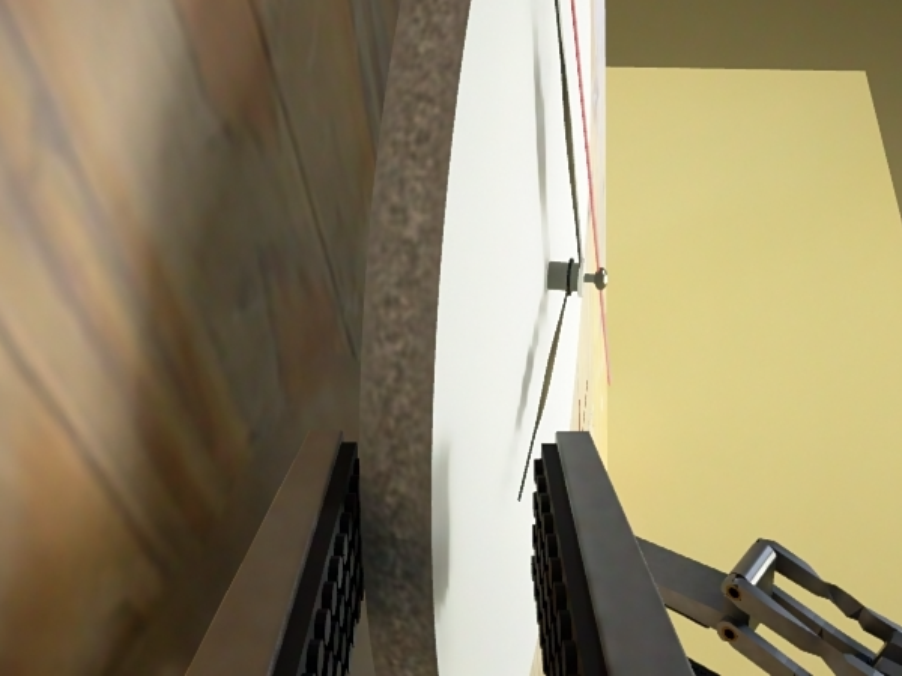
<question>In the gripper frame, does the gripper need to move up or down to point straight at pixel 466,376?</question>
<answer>In the gripper frame, the vertical direction toward pixel 466,376 is up.</answer>
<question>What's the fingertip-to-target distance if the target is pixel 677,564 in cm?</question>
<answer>Estimated at 25.5 centimetres.</answer>
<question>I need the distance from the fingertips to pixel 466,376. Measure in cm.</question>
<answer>Pixel 466,376 is 1.8 centimetres away.</answer>
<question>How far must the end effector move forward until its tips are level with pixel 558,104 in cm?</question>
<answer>Around 9.7 centimetres forward.</answer>
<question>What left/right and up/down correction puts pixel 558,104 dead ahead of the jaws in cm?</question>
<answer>Just 2.4 centimetres to the right and 4.4 centimetres up.</answer>
